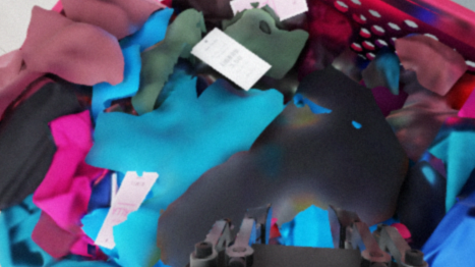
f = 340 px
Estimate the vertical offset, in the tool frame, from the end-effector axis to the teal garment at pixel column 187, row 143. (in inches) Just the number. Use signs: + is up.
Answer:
1.4
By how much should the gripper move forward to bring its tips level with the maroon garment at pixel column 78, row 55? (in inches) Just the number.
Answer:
5.2
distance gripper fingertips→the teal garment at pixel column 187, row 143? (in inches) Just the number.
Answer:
5.9
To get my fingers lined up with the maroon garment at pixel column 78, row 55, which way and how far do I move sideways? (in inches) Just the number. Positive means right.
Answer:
-9.3
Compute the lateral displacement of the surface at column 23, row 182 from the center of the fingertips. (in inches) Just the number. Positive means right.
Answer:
-11.1
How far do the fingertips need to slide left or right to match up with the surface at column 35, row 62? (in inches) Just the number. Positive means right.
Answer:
-11.2
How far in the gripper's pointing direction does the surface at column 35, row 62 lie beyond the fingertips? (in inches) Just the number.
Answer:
5.1
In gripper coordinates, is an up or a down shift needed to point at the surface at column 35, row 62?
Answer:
up
